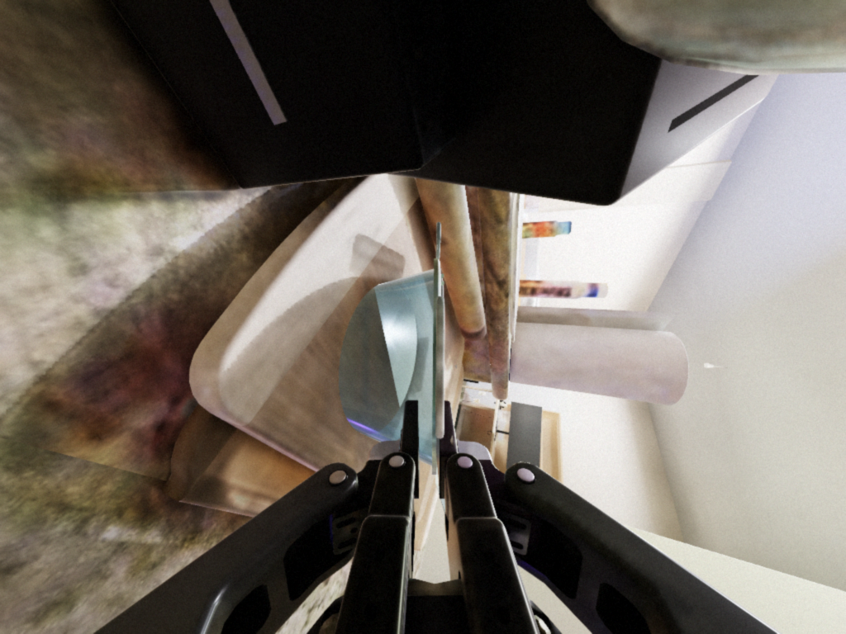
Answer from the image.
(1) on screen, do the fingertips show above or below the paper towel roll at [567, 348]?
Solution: below
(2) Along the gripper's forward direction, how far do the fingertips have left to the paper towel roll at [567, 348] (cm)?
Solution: roughly 34.0 cm
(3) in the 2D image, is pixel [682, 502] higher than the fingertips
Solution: no
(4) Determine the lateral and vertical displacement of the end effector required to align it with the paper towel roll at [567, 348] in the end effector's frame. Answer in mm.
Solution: right: 270 mm / down: 84 mm
